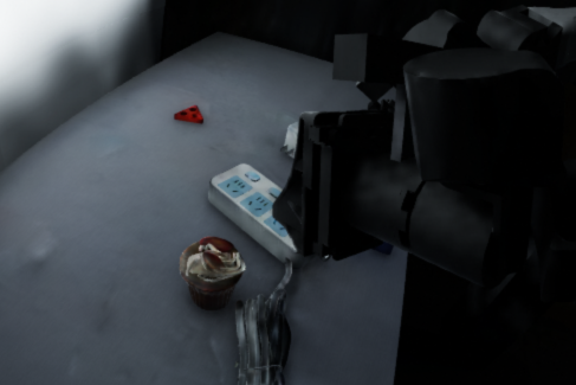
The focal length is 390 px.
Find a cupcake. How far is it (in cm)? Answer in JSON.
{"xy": [206, 282], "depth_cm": 34.5}
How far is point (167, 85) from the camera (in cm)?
70.0
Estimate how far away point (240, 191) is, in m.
0.483
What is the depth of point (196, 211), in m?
0.480
